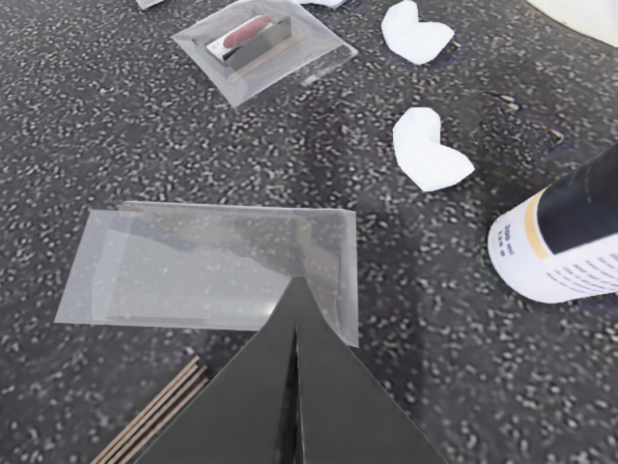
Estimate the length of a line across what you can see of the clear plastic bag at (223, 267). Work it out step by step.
Actual span ≈ 15.1 cm
Endpoints: (75, 255), (357, 278)
Apparent span = √((357 − 75)² + (278 − 255)²) = 283 px
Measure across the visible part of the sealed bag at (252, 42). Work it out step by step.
Actual span ≈ 8.7 cm
Endpoints: (203, 71), (307, 11)
Apparent span = √((307 − 203)² + (71 − 11)²) = 120 px
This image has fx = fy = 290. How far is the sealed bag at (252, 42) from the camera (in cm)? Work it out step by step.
Depth = focal length × actual span / apparent span = 290 × 8.7 / 120 = 21.0 cm
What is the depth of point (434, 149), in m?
0.173
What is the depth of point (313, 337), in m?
0.066
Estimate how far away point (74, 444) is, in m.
0.130
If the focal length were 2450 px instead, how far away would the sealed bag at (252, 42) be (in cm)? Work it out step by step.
Depth = focal length × actual span / apparent span = 2450 × 8.7 / 120 = 177.6 cm
